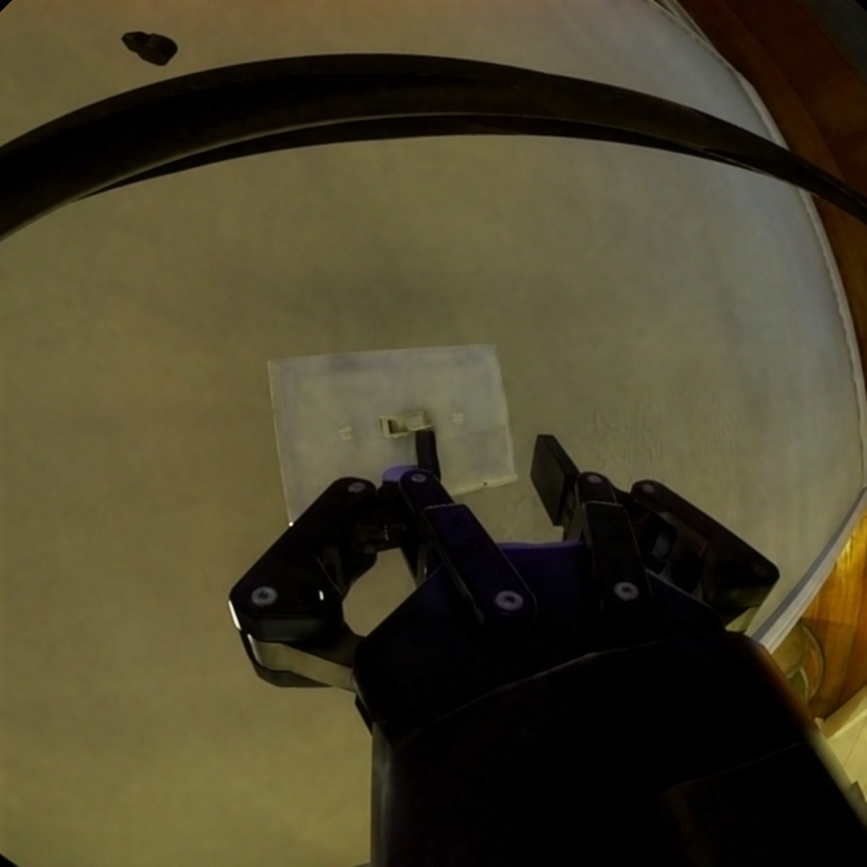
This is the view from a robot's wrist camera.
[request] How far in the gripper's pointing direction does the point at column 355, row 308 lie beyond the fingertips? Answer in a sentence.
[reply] To be level with the point at column 355, row 308, the gripper must still advance 0.066 m.
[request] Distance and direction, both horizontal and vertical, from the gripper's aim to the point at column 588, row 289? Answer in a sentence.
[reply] For a straight-on approach to the point at column 588, row 289, shift the end effector 0.100 m right and 0.066 m up.
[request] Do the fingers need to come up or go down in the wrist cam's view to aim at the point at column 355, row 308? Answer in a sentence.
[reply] As shown by the wrist cam, the gripper reaches the point at column 355, row 308 in aim by moving up.
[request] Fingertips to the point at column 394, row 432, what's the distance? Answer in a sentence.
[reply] The gap between the jaw tips and the point at column 394, row 432 is about 0.054 m.
